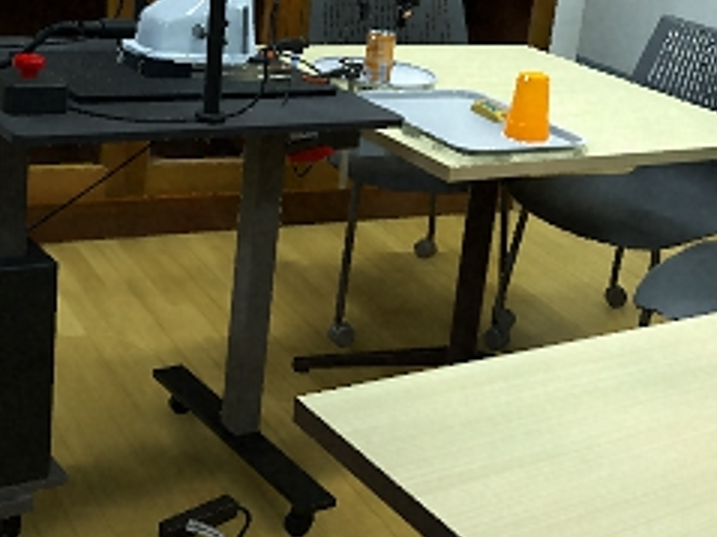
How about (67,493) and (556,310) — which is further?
(556,310)

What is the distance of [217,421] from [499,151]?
2.609 feet

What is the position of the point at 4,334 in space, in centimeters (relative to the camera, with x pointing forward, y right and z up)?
(205.9, -55.1, -10.2)

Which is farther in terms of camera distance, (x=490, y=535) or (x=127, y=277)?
(x=127, y=277)

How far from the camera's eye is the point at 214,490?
8.019ft

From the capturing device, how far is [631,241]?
2.71 metres

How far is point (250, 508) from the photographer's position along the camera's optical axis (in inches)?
94.30

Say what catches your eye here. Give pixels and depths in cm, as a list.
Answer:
- gray chair (613, 205): 295.1 cm
- orange plastic cup (529, 109): 224.8 cm

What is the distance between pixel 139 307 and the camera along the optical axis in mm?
3204

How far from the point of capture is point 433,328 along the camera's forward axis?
10.627 feet

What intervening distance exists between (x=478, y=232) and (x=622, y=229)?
323 millimetres

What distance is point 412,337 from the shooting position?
3.18 metres

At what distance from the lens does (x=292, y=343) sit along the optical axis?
308.3 centimetres

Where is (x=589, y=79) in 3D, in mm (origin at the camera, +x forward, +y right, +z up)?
(2930, 547, 449)

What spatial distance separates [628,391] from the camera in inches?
52.58

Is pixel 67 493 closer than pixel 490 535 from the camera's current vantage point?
No

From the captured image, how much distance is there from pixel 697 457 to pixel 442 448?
25.3 cm

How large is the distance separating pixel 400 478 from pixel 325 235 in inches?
106.62
